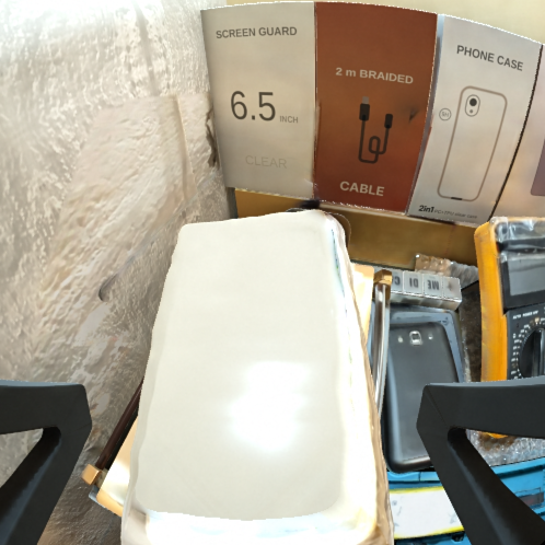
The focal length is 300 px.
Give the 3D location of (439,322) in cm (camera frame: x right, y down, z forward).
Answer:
(16.3, 5.5, 26.4)

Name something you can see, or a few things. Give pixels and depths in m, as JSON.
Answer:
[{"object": "screen guard box", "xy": [257, 118], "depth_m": 0.242}, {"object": "reddish-brown box", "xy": [355, 114], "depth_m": 0.214}, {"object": "yellow multimeter", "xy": [528, 271], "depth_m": 0.184}, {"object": "rectangular slab", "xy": [210, 462], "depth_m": 0.079}]

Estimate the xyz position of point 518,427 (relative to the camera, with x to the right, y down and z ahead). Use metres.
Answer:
(0.043, 0.030, 0.036)

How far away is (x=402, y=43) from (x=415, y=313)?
0.786 ft

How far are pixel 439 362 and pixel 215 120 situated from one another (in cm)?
30.0

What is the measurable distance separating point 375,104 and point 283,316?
18.8 cm

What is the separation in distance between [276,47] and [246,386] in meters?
0.232

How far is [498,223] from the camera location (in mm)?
192

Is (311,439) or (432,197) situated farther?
(432,197)

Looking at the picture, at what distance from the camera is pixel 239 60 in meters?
0.203

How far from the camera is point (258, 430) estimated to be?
8.8 cm

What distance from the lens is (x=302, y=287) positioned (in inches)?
5.08

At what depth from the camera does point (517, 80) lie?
0.145 m

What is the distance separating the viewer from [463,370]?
23.6 cm

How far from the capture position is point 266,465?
0.261 ft

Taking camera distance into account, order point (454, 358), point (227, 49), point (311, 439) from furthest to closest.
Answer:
point (454, 358) > point (227, 49) > point (311, 439)

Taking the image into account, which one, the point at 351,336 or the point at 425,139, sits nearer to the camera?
the point at 351,336

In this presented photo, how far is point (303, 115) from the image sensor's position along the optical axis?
0.749 feet
